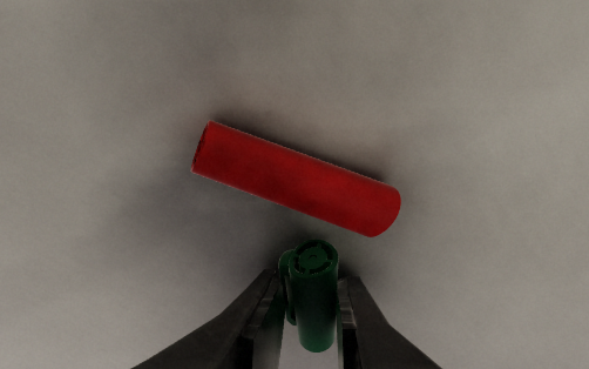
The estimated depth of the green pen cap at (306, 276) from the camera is 12.7 centimetres.
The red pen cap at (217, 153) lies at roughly 10.1 centimetres from the camera.
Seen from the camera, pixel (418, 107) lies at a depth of 10.3 centimetres.
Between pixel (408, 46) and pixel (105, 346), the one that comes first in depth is pixel (408, 46).
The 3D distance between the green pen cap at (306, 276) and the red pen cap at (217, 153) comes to 4.1 centimetres.
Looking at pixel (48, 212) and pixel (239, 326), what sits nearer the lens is pixel (239, 326).
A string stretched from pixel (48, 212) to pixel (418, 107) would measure 9.2 centimetres.
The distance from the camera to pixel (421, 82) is 9.8 centimetres.
